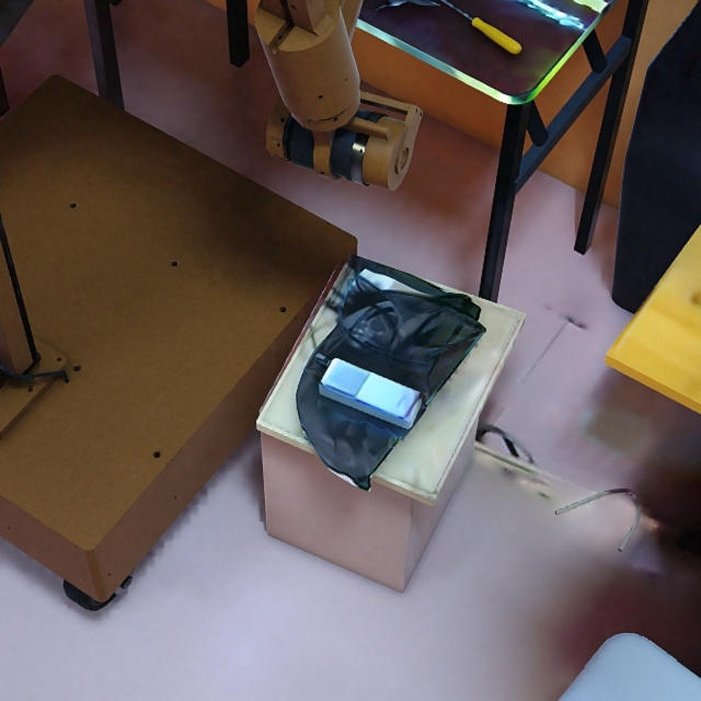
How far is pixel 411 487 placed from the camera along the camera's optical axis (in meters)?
2.019

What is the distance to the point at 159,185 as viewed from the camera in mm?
2357

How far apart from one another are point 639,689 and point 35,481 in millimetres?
815

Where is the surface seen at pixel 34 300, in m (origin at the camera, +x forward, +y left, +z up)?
(2.236, 0.446, 0.070)

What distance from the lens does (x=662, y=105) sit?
6.835ft

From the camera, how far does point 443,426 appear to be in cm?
207.4

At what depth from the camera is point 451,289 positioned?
2194 millimetres

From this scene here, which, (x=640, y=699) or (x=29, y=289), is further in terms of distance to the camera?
(x=29, y=289)

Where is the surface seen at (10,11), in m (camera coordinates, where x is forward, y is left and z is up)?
(1.696, 0.364, 0.363)

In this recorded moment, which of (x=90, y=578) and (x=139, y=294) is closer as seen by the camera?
(x=90, y=578)

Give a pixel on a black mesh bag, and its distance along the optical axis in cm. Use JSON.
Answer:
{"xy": [418, 332], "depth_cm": 210.7}

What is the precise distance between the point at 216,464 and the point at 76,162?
0.513 metres

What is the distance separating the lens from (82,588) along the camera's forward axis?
7.039 feet

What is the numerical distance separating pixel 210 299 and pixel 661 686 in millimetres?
810

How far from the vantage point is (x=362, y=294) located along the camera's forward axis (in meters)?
2.167

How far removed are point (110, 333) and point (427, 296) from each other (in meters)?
0.445

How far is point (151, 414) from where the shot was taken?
7.003ft
